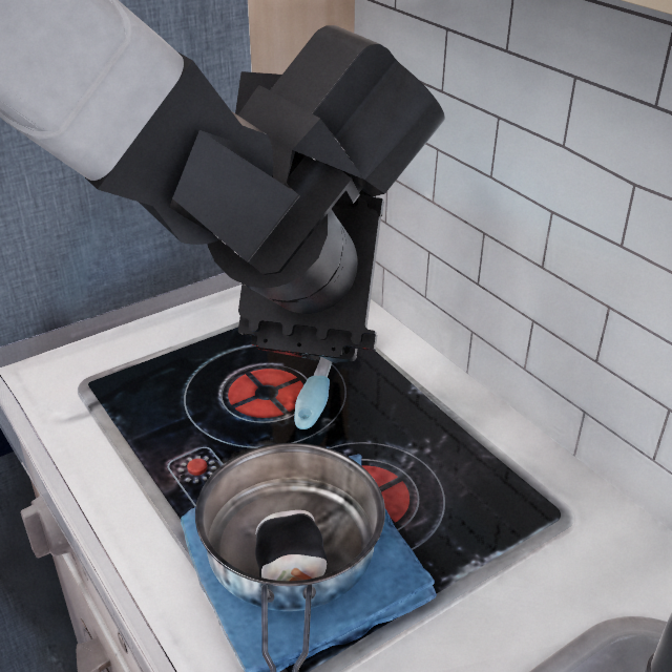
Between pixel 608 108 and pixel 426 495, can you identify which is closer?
pixel 608 108

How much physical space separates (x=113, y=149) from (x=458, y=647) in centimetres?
28.4

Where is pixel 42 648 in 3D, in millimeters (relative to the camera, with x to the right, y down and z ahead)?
(-303, 322, 875)

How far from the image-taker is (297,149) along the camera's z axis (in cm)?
36.0

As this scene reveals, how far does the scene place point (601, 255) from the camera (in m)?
0.452

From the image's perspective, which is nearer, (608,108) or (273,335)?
(608,108)

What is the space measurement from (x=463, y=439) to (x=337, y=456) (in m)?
0.100

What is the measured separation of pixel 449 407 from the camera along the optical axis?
561mm

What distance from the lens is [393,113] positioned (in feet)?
1.236

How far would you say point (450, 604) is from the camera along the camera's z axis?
1.422ft

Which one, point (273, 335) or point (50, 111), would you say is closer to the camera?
point (50, 111)

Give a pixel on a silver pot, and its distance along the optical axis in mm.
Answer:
(286, 487), 486 mm

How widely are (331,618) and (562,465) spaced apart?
0.183m

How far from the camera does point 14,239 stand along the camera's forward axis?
2.097 feet

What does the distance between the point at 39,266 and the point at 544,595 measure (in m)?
0.447

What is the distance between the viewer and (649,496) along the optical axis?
0.482 meters

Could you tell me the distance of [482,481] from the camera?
0.501 meters

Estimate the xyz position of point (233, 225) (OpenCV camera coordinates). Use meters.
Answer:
(-0.041, -0.044, 0.338)
